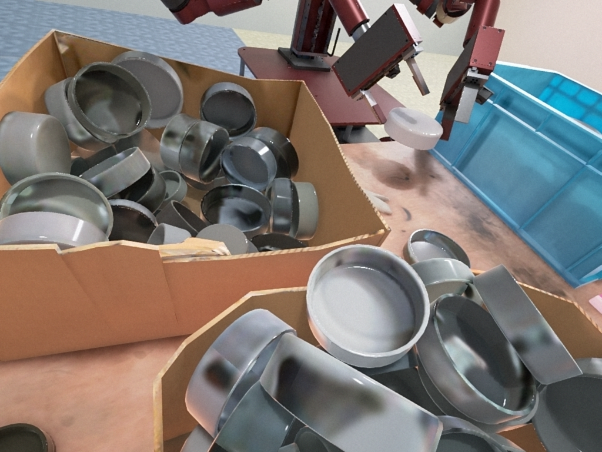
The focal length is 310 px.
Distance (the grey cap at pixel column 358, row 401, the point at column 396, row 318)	12.9cm.
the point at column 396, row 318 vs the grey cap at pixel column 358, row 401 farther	The point at column 396, row 318.
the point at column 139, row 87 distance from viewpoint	46.1cm.
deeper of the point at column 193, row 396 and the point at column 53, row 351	The point at column 53, row 351.
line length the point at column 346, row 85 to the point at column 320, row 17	68.9cm.
